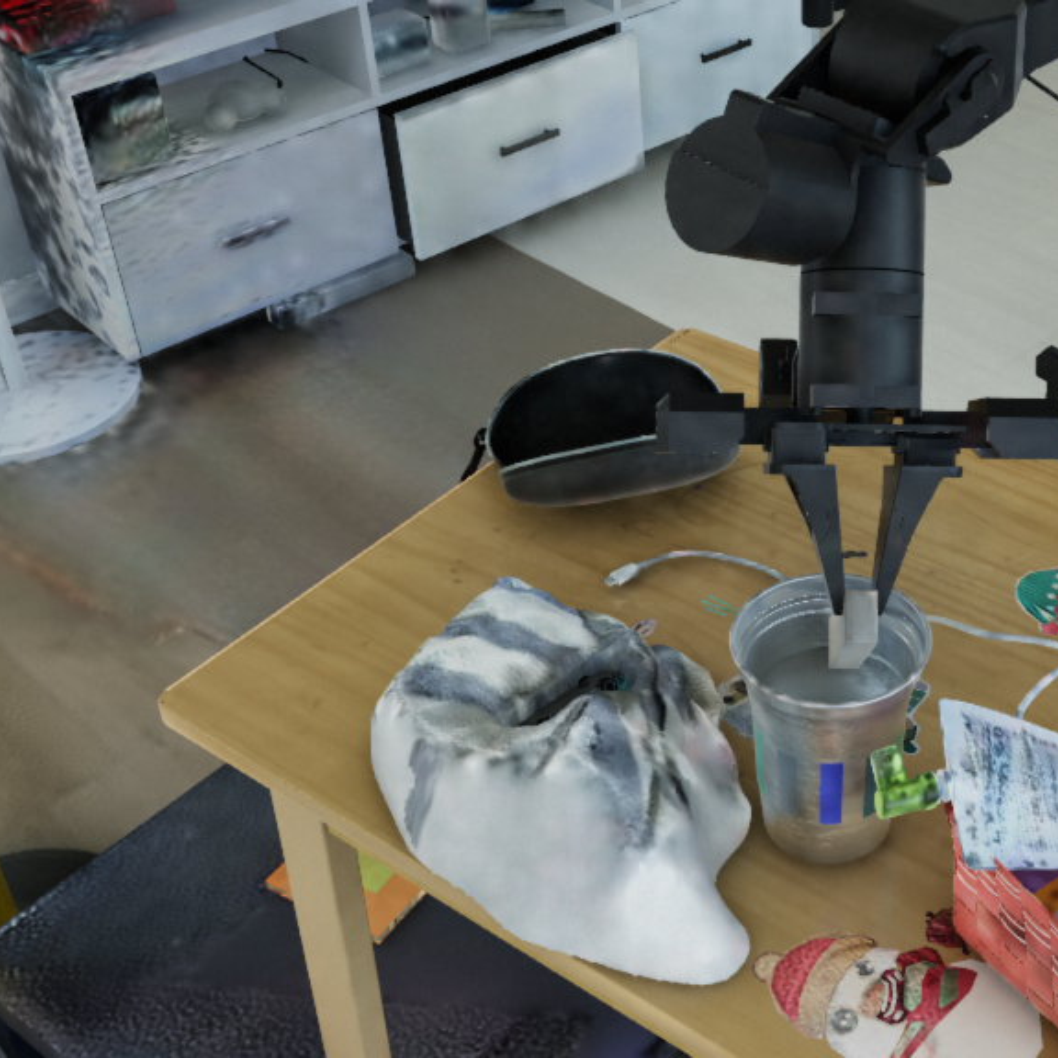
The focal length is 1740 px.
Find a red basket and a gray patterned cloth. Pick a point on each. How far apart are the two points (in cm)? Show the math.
Red basket: at (1027, 952), depth ≈ 78.1 cm
Gray patterned cloth: at (561, 832), depth ≈ 83.4 cm
Gap across the image ≈ 22.0 cm
Depth gap = 83.4 - 78.1 = 5.3 cm
Total distance = √(gap across the image² + depth gap²) = √(22.0² + 5.3²) = 22.6 cm
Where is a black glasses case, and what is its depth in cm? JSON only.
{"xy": [594, 450], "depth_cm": 107.1}
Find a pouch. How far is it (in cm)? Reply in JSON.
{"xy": [1022, 766], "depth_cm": 79.6}
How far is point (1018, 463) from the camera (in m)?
1.15
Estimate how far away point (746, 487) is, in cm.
113.8
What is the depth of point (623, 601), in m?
1.05
